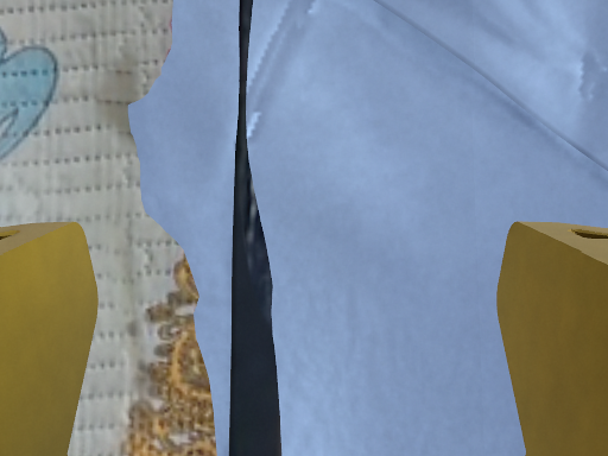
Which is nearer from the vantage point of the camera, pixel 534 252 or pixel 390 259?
pixel 534 252

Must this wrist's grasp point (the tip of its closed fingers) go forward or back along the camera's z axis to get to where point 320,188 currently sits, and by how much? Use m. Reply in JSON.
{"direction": "forward", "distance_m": 0.153}

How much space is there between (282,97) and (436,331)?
4.26 inches

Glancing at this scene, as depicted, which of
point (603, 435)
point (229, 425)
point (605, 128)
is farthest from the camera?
point (229, 425)

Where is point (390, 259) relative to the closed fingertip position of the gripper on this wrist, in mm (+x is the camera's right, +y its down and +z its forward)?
(34, 9, 149)

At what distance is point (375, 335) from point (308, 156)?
0.074 meters

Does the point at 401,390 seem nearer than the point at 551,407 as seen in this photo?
No

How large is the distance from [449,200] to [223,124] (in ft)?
0.308

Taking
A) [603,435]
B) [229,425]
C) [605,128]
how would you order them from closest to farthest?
1. [603,435]
2. [605,128]
3. [229,425]

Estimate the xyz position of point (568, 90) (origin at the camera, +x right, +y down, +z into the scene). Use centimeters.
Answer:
(9.6, -5.0, 22.1)

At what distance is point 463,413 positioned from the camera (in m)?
0.231

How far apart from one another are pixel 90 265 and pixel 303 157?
0.160 m

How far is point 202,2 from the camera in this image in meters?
0.241

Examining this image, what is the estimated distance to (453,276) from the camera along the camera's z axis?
229mm

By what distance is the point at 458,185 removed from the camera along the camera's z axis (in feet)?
0.746

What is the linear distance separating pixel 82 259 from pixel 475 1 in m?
0.186

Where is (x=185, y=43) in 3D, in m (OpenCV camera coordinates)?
(-0.048, -0.075, 0.245)

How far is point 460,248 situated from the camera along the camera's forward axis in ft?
0.748

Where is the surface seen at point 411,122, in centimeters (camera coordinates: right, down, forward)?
(4.0, -4.0, 22.8)

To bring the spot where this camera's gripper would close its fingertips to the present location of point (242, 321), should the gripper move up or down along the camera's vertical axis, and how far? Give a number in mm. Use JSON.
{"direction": "down", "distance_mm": 34}

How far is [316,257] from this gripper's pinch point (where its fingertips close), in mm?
155

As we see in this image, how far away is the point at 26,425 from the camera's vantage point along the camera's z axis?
6.2 centimetres

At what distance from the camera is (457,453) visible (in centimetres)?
23.2

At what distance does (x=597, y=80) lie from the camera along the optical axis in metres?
0.221

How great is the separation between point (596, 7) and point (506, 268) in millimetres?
181

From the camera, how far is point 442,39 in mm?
219

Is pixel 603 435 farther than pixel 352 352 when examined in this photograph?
No
